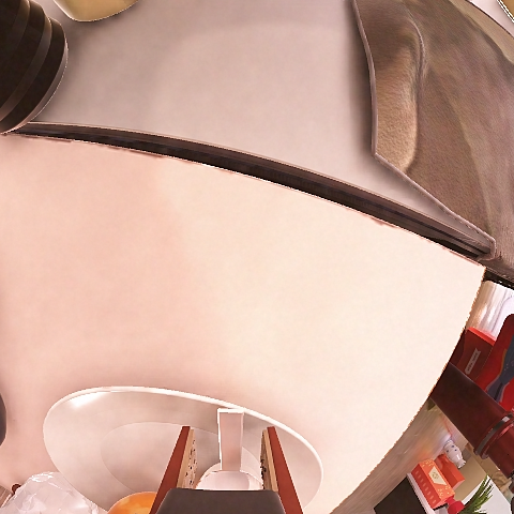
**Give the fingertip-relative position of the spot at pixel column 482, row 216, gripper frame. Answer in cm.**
14.7 to the right, 11.4 up, 0.7 forward

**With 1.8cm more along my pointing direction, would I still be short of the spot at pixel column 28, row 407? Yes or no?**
Yes

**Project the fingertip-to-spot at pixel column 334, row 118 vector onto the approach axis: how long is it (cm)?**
0.7

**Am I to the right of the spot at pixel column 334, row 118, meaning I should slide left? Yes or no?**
No

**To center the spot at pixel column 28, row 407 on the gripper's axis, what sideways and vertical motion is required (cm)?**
15.4 to the left, 2.6 down

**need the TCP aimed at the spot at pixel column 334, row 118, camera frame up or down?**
up

